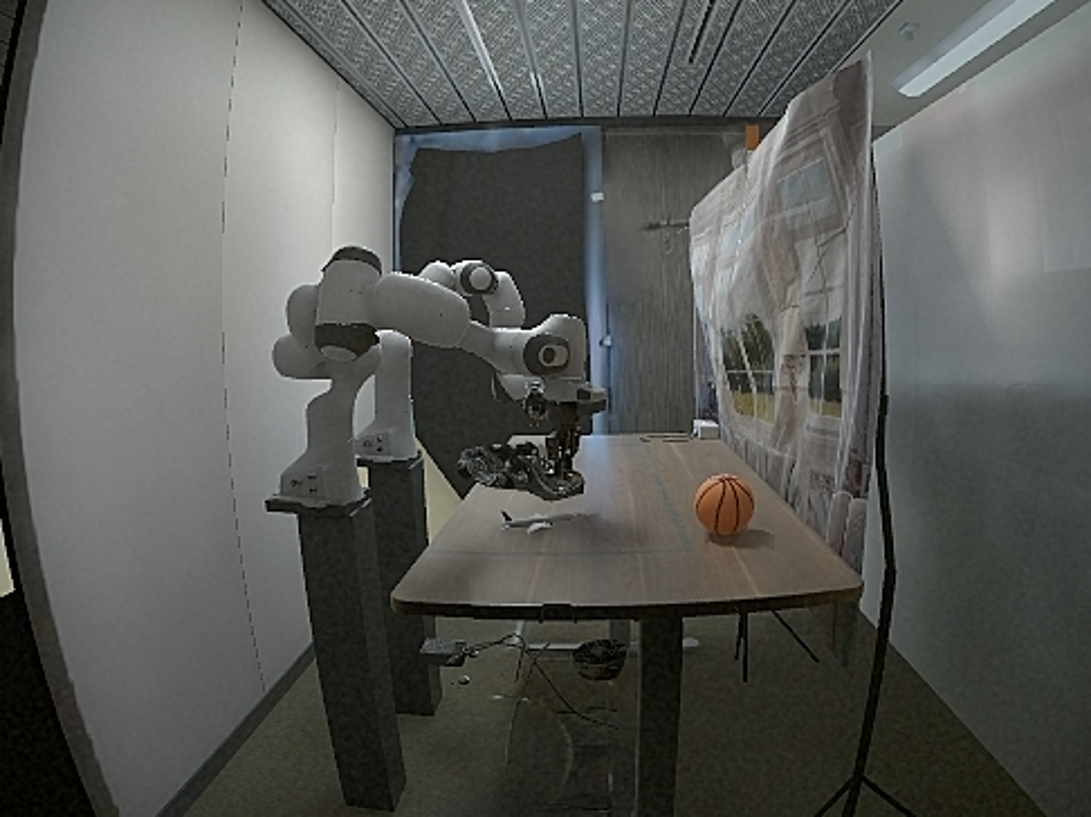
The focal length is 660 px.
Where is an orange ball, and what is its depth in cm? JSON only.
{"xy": [723, 508], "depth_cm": 115.8}
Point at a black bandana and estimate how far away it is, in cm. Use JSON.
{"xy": [506, 467], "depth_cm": 163.3}
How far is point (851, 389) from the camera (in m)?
1.109
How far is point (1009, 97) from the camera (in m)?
1.437
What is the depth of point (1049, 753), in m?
1.101
